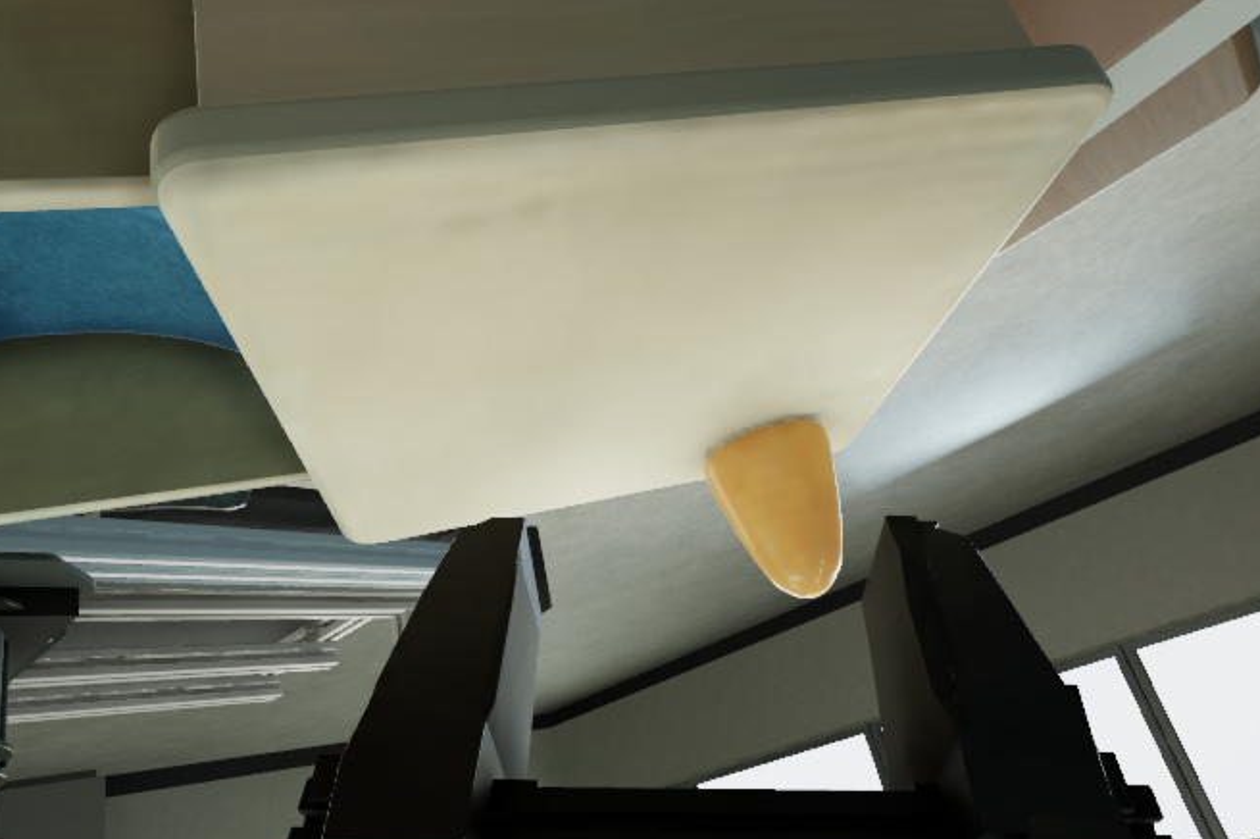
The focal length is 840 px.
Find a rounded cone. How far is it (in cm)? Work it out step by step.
Location: (783, 539)
Edges: (754, 431), (830, 584)
Size in the image = sqrt((830 - 754)^2 + (584 - 431)^2) = 171 px
Actual size: about 4.5 cm
Depth = focal length * actual size / size in the image = 840 * 4.5 / 171 = 22.1 cm
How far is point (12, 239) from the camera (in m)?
0.18
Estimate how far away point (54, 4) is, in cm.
13.2
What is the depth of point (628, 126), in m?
0.12
